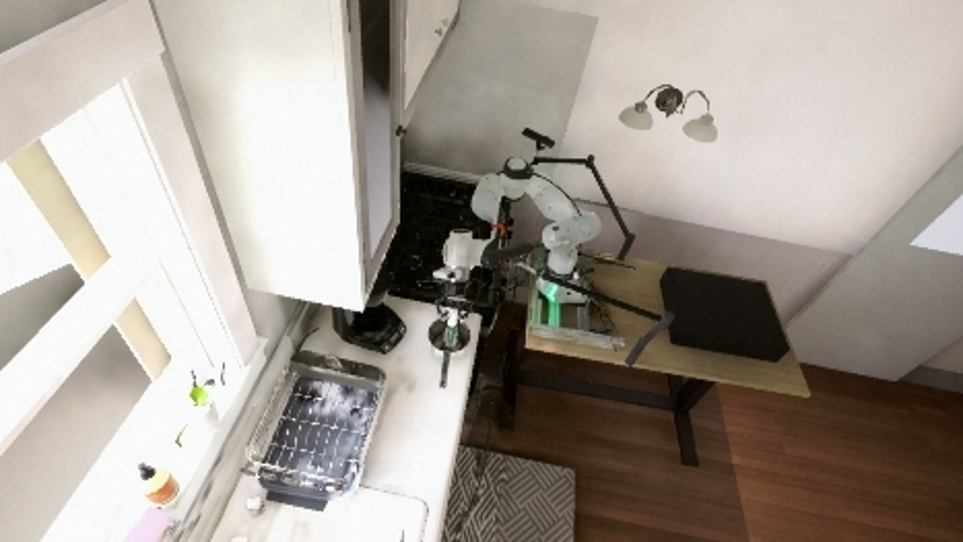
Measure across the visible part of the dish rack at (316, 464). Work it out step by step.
True size ≈ 37.7 cm
Edges: (291, 504), (327, 381)
Size in pixels = √((327 − 291)² + (504 − 381)²) = 128 px
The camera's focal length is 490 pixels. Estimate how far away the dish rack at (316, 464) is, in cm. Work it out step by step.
Distance from the camera = focal length × true size ÷ size in pixels = 490 × 37.7 ÷ 128 = 144.3 cm
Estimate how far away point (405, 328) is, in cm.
184.6
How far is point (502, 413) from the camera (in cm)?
253.4
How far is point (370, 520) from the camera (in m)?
1.487
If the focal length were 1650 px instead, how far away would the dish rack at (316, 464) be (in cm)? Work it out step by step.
Distance from the camera = focal length × true size ÷ size in pixels = 1650 × 37.7 ÷ 128 = 486.0 cm
